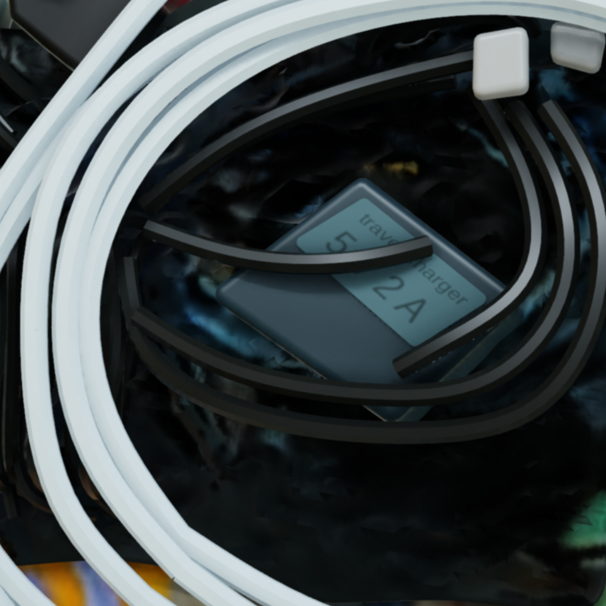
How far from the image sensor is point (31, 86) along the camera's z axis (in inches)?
24.80

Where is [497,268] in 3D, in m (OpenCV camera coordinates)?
(0.048, -0.009, 0.580)

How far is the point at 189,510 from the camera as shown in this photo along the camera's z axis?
60.8 centimetres

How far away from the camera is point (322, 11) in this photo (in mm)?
554

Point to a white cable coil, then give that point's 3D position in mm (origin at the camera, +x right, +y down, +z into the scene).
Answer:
(307, 4), at (1, -70, 555)

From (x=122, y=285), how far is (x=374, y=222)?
0.063m

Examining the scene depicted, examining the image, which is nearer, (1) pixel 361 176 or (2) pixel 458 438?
(2) pixel 458 438

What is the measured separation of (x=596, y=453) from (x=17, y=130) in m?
0.175

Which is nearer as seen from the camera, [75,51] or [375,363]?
[375,363]

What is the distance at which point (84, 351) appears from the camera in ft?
1.866

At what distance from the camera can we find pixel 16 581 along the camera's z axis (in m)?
0.579

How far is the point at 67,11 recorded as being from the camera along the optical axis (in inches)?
24.01

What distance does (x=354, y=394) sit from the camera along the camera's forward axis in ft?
1.804

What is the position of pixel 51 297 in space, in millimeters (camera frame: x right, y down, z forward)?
(-62, -1, 581)

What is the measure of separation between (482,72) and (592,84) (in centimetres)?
4.6

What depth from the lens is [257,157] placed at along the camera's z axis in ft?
1.964

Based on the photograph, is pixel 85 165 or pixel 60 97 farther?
pixel 85 165
